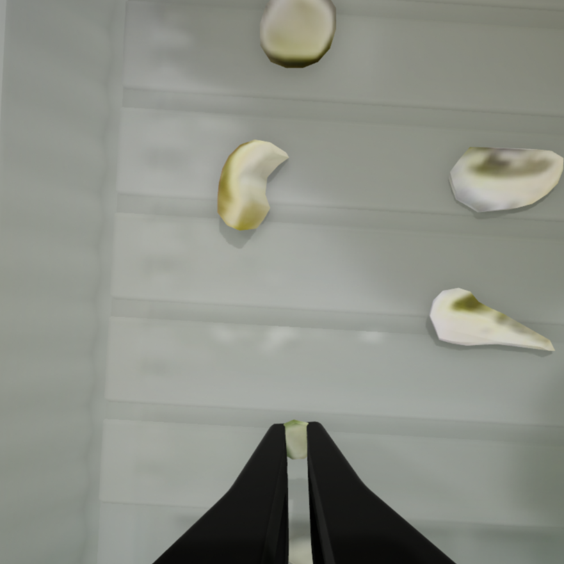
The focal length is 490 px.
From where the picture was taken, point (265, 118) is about 13.9 cm away.
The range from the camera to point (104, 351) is 14.1 cm.
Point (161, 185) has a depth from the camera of 14.0 cm.
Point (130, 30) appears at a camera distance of 13.9 cm.
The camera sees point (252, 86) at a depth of 13.9 cm.
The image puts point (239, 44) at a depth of 13.9 cm.
